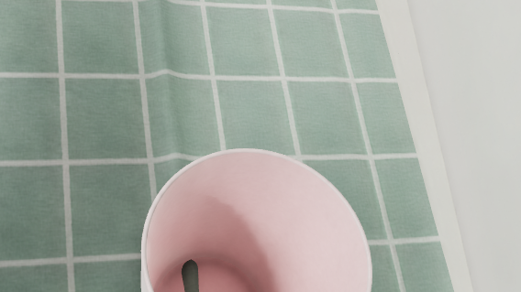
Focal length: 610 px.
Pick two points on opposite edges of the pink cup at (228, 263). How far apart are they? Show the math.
Physical span ≈ 8.0 cm
Edge pixels: (141, 263), (371, 263)
Span in the image = 371 - 141 = 230 px
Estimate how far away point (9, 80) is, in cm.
29.1
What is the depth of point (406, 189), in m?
0.317
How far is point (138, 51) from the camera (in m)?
0.312
